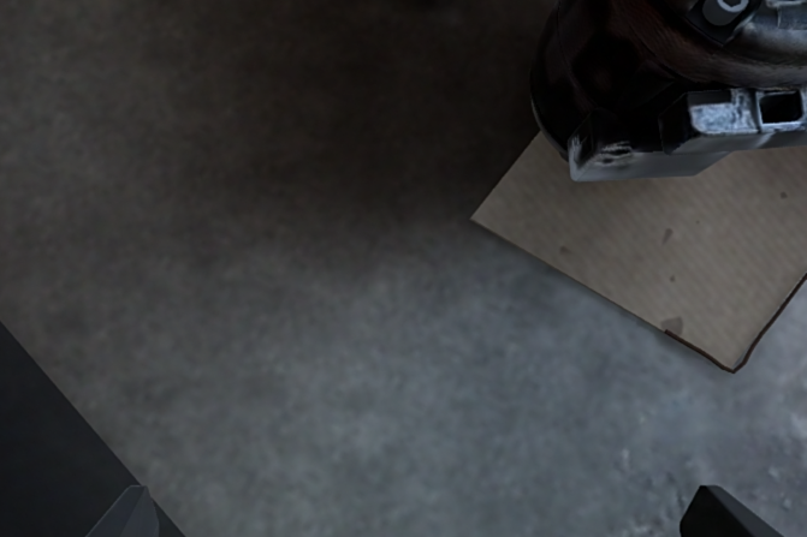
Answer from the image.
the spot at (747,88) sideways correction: 14.9 cm right.
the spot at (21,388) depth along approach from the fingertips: 15.4 cm.
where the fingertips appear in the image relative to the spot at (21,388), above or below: Below.
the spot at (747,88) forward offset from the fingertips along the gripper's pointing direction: 18.3 cm.
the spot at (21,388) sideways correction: 17.8 cm left.
